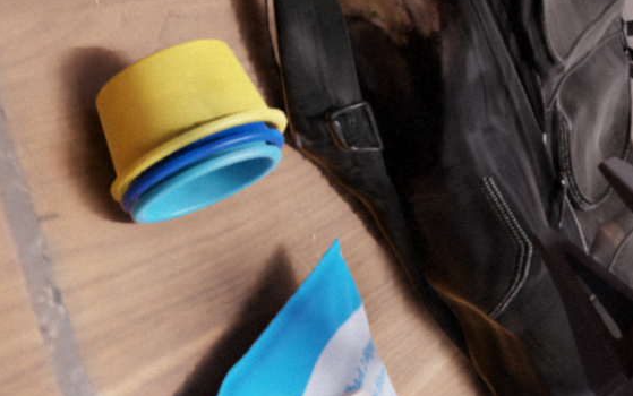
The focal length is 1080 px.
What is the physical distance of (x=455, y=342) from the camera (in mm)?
816

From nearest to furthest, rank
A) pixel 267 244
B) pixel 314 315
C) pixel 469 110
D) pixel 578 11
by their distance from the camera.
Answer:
pixel 314 315 < pixel 267 244 < pixel 469 110 < pixel 578 11

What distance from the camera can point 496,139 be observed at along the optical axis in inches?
26.84

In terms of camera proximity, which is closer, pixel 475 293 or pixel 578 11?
pixel 475 293

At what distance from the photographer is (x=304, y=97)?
2.122 feet

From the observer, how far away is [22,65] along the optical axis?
470mm

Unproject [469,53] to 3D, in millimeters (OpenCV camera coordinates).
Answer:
(93, -88, 659)

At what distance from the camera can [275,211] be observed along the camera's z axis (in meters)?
0.64

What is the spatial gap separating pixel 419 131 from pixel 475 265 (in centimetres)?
10.0

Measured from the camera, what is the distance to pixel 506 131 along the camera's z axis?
68.7cm

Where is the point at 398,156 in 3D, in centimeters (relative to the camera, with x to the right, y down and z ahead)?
(5.3, -2.7, 69.9)

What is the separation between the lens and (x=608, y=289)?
1.657 ft

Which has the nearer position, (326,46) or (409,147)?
(326,46)

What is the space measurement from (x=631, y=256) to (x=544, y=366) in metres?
0.12

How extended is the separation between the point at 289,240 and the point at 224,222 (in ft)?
0.22

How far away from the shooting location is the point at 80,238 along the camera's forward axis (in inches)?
18.74

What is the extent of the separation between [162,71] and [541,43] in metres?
0.32

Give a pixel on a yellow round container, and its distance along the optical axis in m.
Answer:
[139, 128], 0.466 m
